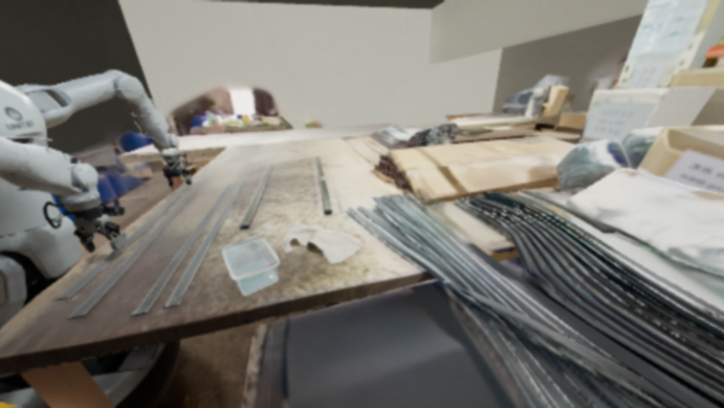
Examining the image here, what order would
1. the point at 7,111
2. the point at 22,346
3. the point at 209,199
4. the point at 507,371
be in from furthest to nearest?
the point at 209,199, the point at 7,111, the point at 22,346, the point at 507,371

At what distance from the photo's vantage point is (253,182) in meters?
1.529

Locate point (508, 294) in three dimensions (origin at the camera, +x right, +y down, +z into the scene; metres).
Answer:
(0.345, 0.214, 0.579)

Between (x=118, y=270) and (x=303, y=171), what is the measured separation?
1114 mm

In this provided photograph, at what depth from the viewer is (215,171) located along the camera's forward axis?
180.2cm

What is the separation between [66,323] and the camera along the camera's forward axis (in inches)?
22.90

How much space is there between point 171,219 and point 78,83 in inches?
23.41

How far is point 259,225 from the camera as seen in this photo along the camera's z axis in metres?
1.012

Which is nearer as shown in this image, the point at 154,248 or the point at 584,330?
the point at 584,330

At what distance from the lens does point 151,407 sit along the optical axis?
1026 mm

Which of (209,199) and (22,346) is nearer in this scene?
(22,346)

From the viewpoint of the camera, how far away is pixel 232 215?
110.7cm

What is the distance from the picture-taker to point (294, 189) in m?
1.391

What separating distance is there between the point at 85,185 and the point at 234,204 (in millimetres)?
540

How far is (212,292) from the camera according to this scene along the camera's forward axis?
0.665m

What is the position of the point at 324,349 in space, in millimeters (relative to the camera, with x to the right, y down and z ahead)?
(-81, 309, 525)

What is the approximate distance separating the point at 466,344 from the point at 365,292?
27.0 cm
